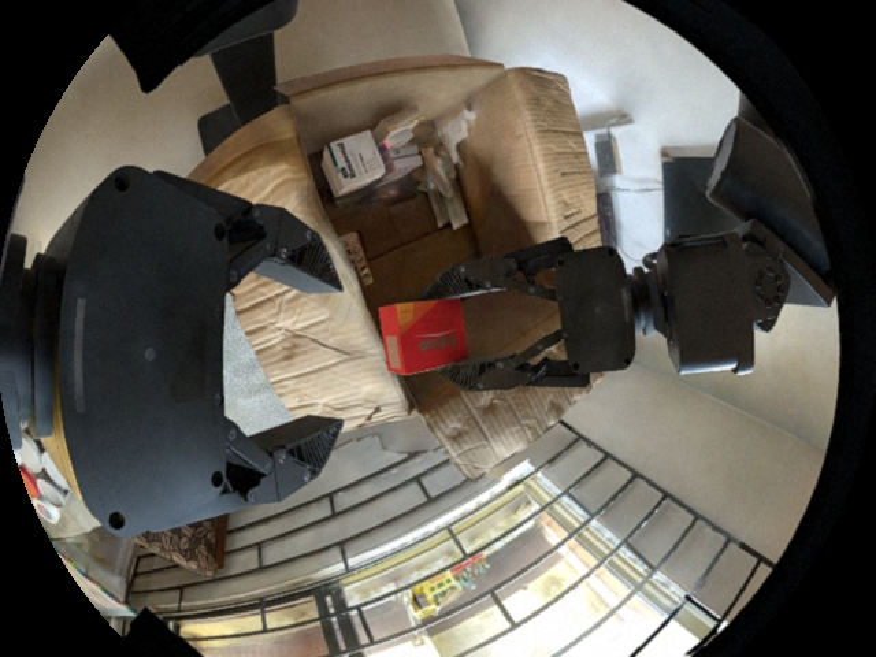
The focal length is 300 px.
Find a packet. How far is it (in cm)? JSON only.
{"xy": [446, 210], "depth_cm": 51.4}
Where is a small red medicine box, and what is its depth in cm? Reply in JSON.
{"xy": [409, 326], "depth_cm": 23.0}
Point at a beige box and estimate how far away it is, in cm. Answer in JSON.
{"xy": [382, 132], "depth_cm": 31.9}
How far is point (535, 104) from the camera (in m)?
0.310
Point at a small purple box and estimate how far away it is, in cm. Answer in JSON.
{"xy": [393, 167], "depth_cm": 34.8}
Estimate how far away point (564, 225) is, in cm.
38.0
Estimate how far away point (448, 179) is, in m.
0.500
